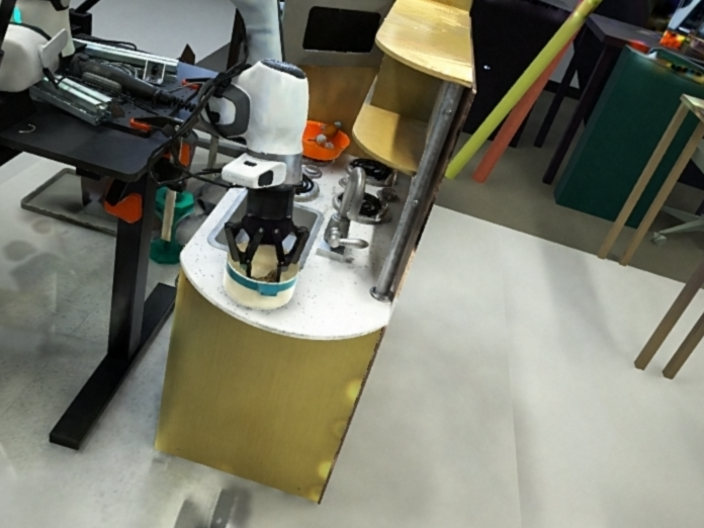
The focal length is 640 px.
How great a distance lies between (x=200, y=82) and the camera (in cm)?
129.9

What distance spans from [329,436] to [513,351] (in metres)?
0.979

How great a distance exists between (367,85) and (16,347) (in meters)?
1.094

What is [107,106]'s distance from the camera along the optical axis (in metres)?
1.102

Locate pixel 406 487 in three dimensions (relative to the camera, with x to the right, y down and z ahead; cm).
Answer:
(12.8, 53.3, 154.9)

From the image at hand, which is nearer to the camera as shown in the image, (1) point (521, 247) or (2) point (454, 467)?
(2) point (454, 467)

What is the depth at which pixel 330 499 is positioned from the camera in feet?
4.797

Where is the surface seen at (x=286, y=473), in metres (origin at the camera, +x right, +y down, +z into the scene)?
(-0.145, 0.462, 1.414)

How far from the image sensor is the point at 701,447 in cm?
197.4

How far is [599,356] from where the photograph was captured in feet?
7.325

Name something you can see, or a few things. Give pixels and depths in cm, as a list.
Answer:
- black cylinder (104, 80): 118.0 cm
- tap spout (351, 188): 118.0 cm

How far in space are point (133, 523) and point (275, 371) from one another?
1.392ft

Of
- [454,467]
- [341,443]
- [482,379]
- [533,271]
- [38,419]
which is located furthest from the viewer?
[533,271]

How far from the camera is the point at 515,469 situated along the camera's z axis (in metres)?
1.692

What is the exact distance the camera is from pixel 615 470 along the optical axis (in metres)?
1.790

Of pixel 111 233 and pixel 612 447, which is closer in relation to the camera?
pixel 612 447

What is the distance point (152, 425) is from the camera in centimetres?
149.3

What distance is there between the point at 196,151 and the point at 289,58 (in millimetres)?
1462
